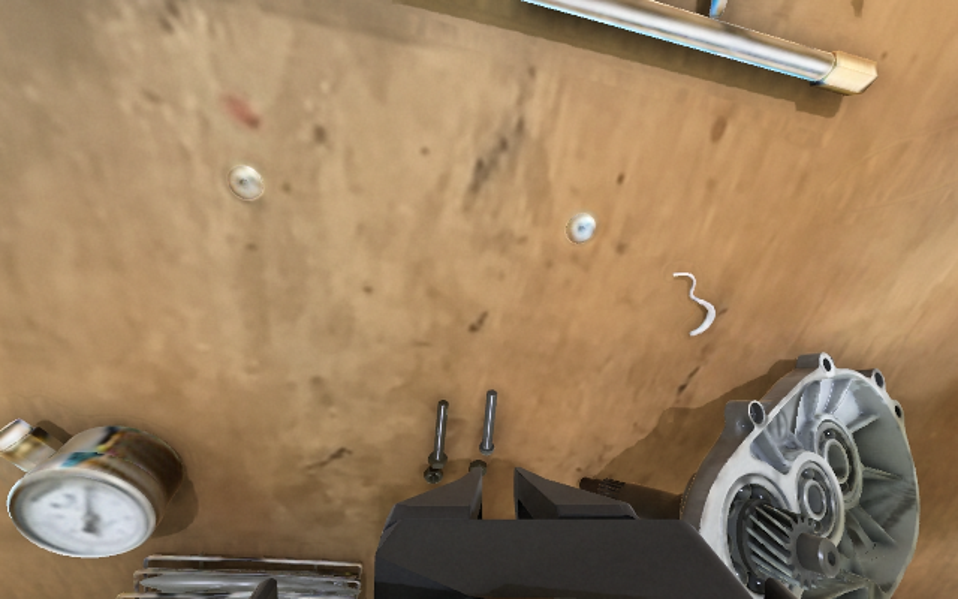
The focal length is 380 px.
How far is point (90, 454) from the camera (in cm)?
17.4
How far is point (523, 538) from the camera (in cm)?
8.1
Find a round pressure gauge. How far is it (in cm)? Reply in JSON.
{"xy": [68, 506], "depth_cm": 17.4}
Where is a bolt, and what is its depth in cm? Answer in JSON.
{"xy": [488, 423], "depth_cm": 21.1}
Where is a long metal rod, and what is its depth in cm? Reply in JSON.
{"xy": [776, 50], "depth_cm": 14.4}
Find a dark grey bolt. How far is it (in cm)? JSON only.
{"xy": [436, 458], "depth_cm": 21.6}
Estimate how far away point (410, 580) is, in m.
0.07
